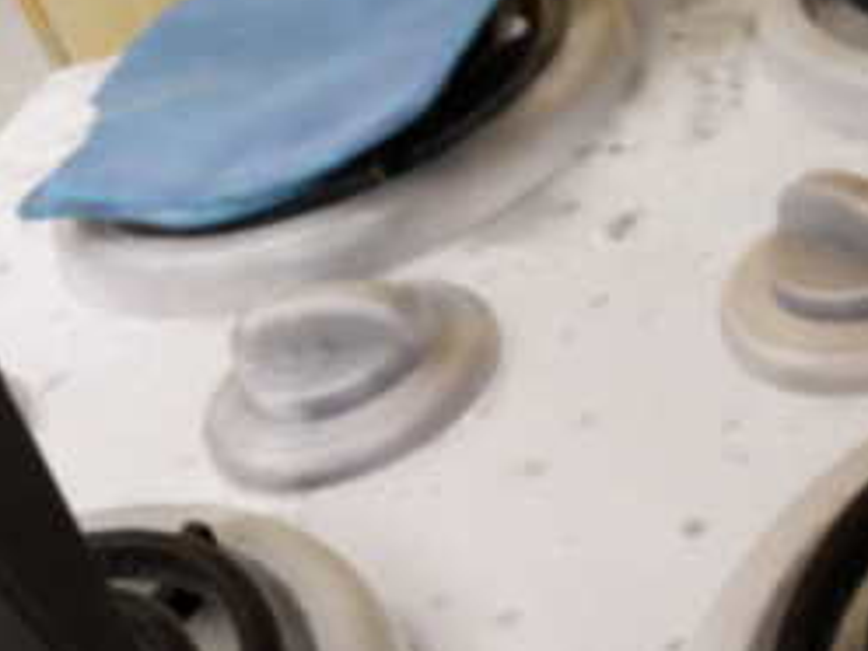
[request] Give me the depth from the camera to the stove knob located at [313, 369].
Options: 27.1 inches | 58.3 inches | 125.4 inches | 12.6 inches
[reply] 12.6 inches
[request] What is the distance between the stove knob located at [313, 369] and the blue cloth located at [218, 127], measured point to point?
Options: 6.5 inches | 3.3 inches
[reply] 3.3 inches
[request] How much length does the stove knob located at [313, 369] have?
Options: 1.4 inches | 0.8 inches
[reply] 1.4 inches
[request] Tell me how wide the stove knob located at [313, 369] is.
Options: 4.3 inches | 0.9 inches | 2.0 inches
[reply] 0.9 inches
